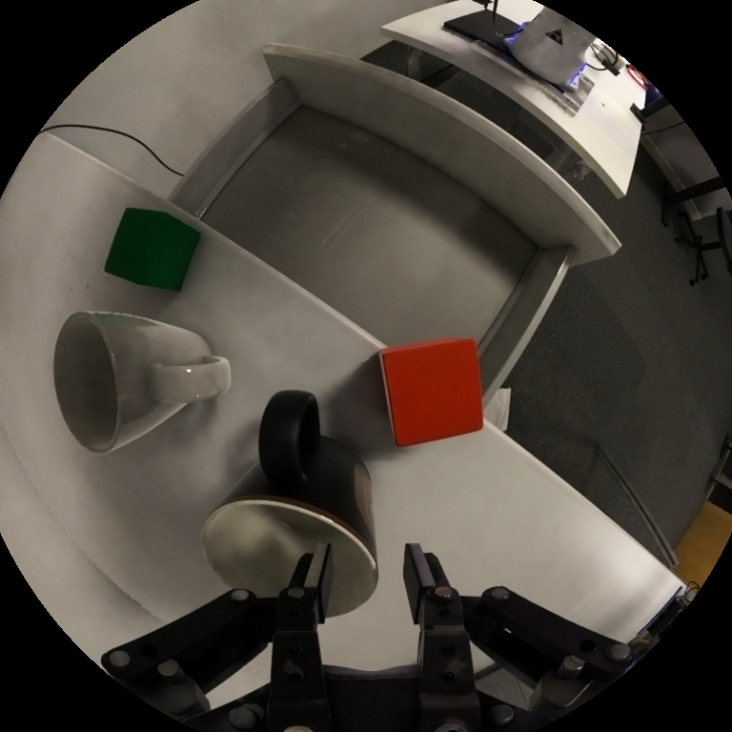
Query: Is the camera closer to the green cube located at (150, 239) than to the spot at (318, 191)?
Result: yes
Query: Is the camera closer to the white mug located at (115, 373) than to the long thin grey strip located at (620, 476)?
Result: yes
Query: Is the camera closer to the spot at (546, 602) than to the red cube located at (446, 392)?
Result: no
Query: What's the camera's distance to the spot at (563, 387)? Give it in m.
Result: 1.093 m
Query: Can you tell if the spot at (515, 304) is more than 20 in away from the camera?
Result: no
